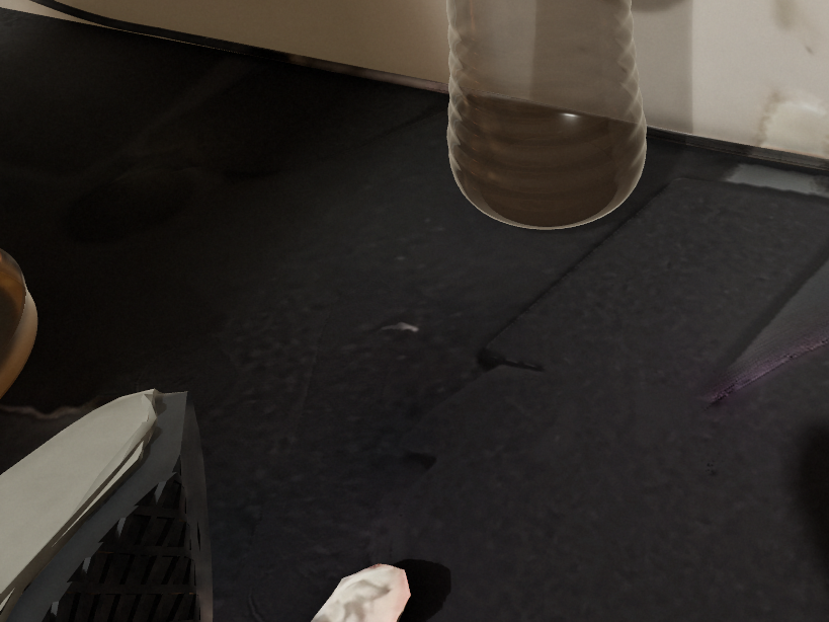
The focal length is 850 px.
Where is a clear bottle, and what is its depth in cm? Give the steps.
Pixel: (536, 164)
Opposite edges: (448, 39), (633, 28)
Span in the image = √((633 - 448)² + (39 - 28)²) = 185 px
Physical span ≈ 7.0 cm
Distance = focal length · physical span / span in the image = 850 · 7.0 / 185 = 32.2 cm
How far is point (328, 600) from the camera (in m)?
0.245
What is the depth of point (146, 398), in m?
0.063
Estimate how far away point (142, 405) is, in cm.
6.3
